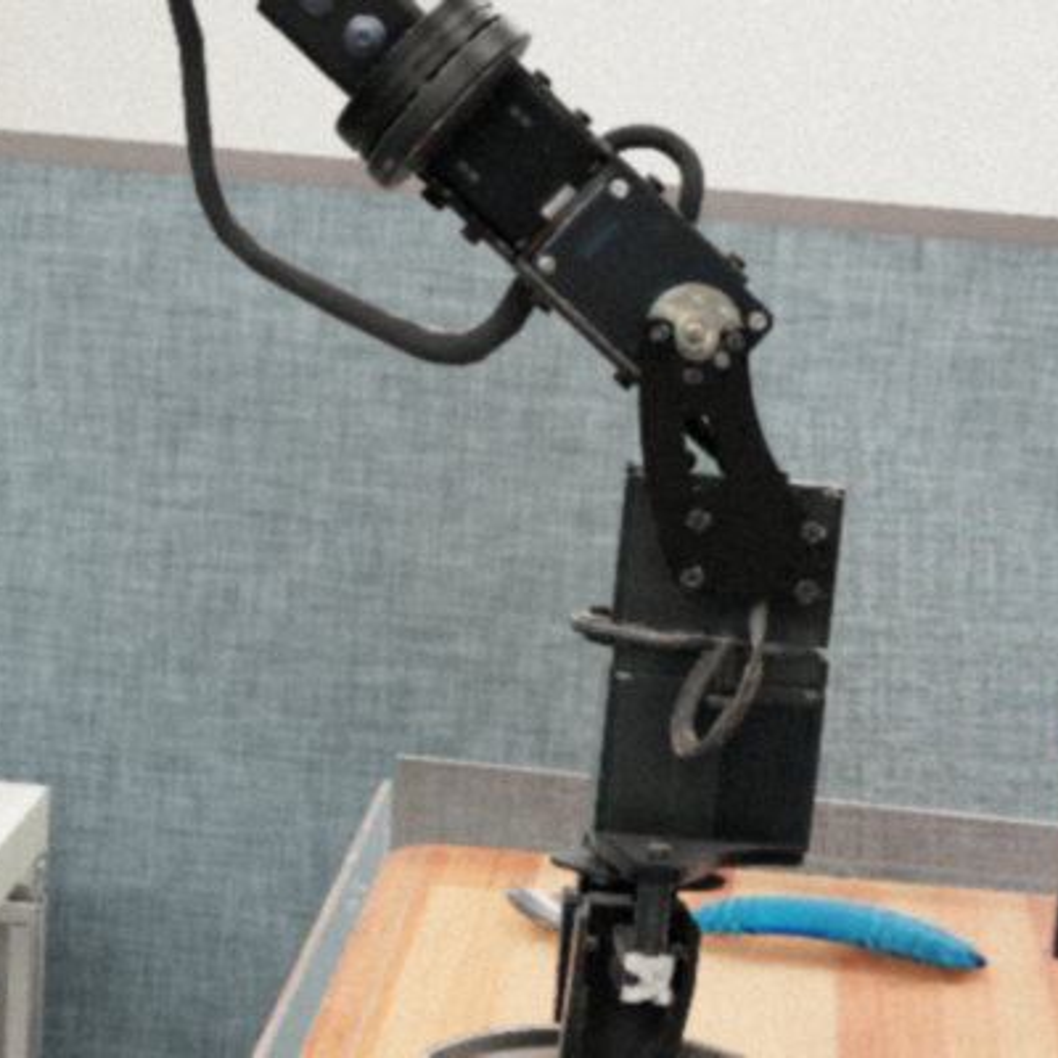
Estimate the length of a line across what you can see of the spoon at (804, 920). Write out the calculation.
Real size ≈ 8.0 cm
Opposite edges: (701, 905), (973, 947)
Size in pixels = √((973 - 701)² + (947 - 905)²) = 275 px
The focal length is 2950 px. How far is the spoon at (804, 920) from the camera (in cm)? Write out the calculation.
Depth = focal length × real size / size in pixels = 2950 × 8.0 / 275 = 85.8 cm
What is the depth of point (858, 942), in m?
0.852
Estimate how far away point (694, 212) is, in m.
0.643
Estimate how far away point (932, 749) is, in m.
0.973
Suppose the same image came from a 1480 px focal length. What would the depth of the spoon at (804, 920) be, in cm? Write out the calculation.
Depth = focal length × real size / size in pixels = 1480 × 8.0 / 275 = 43.1 cm
